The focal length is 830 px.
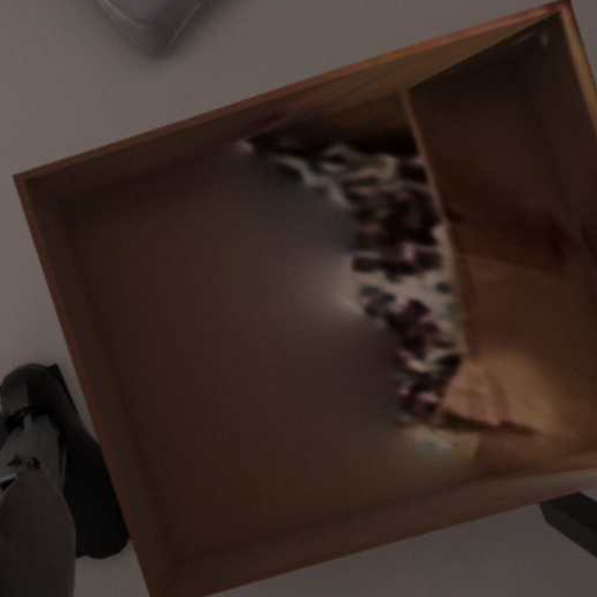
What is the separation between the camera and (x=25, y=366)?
0.79 metres

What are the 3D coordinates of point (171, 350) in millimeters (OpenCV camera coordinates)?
(-97, 41, 630)

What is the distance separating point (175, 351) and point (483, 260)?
243 mm

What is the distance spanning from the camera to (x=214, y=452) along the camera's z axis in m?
0.63

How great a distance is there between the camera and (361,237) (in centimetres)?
64.1

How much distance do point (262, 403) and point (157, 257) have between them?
0.14 metres

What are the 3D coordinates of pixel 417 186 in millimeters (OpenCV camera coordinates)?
(88, -81, 641)

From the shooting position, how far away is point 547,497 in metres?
0.54

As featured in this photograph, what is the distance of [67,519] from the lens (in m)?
0.61

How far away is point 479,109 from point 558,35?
0.288 feet

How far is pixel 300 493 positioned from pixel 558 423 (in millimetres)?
203

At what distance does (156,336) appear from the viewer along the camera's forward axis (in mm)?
630

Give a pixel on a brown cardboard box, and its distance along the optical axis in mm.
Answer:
(439, 276), 640 mm

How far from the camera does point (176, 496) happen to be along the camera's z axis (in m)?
0.62

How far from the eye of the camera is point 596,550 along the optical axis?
683mm
